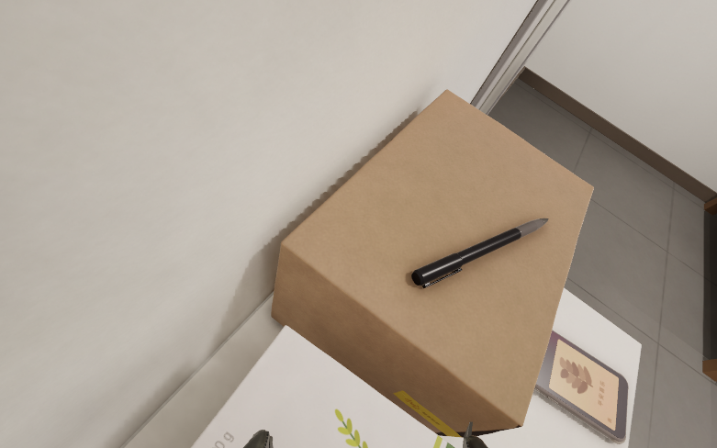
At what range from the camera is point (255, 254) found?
0.738ft

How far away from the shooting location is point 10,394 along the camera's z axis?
109 mm

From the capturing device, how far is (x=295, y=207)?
0.232m

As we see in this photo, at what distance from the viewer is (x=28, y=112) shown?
6.7 cm

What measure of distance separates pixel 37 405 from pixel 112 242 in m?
0.082

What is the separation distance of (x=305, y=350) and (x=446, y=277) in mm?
104

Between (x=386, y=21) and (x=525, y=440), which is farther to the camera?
(x=525, y=440)

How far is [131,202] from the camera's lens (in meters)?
0.104

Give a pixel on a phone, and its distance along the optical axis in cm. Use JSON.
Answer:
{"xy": [592, 397], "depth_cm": 34.9}

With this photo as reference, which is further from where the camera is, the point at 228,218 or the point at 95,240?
the point at 228,218

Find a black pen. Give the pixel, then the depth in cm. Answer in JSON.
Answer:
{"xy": [471, 252], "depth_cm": 22.9}

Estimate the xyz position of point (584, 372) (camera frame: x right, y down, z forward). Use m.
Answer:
(0.259, 0.172, 0.363)

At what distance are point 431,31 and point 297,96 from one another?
0.146 meters

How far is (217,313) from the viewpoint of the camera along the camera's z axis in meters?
0.233

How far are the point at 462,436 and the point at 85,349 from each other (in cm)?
24.8

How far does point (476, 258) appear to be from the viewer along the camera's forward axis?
9.19 inches

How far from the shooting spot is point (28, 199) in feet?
0.253

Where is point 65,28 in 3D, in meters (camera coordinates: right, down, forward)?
(-0.055, -0.037, 0.065)

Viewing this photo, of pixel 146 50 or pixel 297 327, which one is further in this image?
pixel 297 327
